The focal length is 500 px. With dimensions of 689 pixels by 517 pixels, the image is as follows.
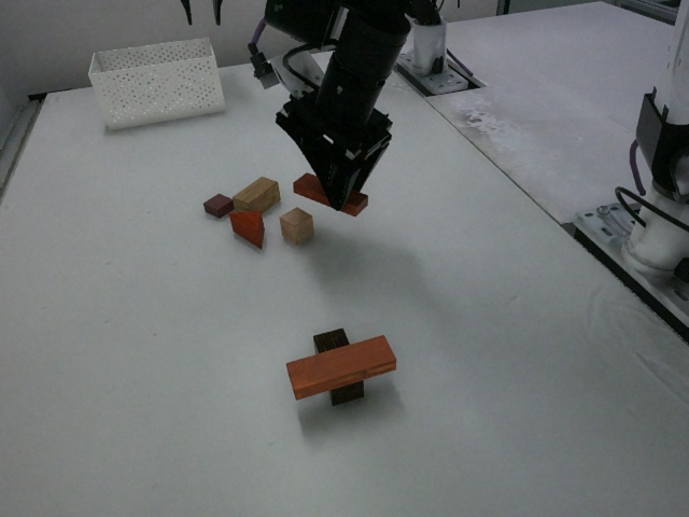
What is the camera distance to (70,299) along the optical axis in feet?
1.820

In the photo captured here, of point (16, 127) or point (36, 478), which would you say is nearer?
point (36, 478)

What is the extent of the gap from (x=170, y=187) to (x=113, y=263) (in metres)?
0.167

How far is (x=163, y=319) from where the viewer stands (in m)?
0.525

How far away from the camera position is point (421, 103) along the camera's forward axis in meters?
0.903

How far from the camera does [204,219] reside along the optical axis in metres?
0.661

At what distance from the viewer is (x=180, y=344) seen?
0.498 m

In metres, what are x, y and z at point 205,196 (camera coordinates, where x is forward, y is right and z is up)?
(0.703, -0.196, 0.087)

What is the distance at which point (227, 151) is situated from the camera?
80.2cm

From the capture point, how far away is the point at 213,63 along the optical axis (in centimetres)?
86.3

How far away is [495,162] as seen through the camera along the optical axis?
72.7cm

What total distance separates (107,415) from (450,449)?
0.297m

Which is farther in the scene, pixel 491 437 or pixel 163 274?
pixel 163 274

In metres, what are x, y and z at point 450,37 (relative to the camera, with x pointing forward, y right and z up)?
(1.168, 0.248, 0.517)

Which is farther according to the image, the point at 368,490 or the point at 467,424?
the point at 467,424

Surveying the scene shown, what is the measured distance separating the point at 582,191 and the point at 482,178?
0.426 feet

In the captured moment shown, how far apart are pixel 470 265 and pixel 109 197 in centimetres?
51.0
